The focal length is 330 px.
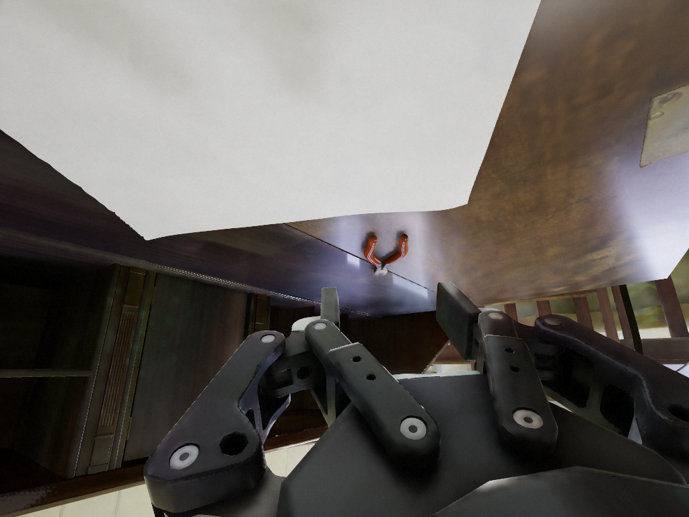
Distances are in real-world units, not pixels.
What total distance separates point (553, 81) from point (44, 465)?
59.1 centimetres

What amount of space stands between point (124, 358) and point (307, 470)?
42.0cm

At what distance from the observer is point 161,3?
4.93 inches

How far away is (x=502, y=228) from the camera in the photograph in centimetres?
33.9

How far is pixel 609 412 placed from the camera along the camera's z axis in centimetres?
10.4

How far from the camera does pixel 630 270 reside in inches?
19.89

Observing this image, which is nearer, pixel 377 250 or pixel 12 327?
pixel 377 250

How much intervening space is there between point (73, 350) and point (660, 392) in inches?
21.41

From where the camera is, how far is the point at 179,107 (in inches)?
6.82

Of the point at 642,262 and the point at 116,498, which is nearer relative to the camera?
the point at 642,262

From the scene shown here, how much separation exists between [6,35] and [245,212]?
0.166 metres

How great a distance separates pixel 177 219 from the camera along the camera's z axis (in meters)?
0.292

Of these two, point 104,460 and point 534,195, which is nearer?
point 534,195

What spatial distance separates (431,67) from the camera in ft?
0.512

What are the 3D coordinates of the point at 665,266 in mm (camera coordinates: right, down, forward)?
(476, 12, 491)

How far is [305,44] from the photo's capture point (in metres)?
0.143

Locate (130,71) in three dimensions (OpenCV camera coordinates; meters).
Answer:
(-0.098, -0.086, 0.153)
